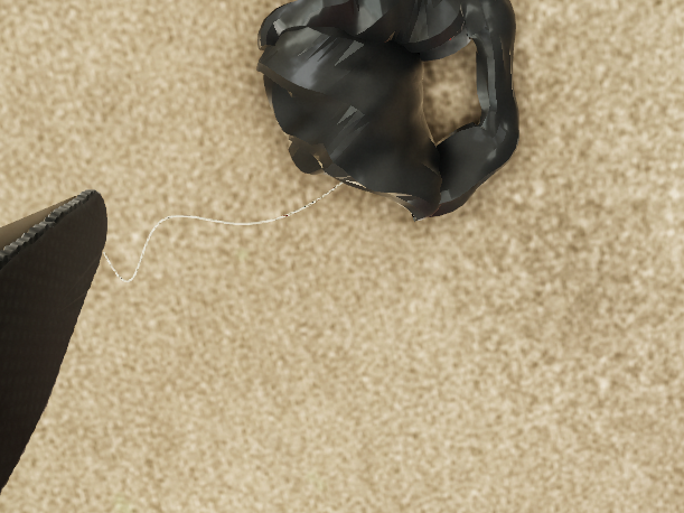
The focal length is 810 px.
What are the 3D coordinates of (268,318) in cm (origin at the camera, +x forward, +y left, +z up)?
(22.2, 2.0, -1.7)

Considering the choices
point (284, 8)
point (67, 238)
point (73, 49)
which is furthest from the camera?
point (73, 49)

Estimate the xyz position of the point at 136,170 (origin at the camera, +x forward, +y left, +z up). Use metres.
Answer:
(0.218, 0.055, 0.023)

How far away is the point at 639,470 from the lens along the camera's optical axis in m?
0.226

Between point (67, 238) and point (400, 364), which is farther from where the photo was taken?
point (400, 364)

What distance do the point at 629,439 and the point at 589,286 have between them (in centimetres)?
4.6

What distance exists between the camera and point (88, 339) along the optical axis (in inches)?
8.80

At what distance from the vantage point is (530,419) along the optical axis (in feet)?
0.737

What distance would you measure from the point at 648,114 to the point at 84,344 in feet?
0.540

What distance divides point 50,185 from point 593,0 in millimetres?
151

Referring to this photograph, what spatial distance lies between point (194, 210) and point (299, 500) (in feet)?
0.284

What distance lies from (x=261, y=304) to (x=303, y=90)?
0.060m

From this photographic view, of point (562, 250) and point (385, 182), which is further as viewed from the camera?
point (562, 250)

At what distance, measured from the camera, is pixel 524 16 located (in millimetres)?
211

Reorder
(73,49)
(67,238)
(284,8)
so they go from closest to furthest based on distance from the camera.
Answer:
(67,238) < (284,8) < (73,49)

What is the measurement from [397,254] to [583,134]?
59 mm

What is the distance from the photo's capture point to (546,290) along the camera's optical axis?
0.722ft

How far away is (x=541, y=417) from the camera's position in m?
0.225

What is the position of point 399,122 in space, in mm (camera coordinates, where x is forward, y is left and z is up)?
(198, -14, 33)

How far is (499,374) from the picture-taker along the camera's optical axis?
0.223 m

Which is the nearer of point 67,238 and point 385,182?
point 67,238

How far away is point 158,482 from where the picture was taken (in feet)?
0.750

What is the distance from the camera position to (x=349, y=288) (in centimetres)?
22.1
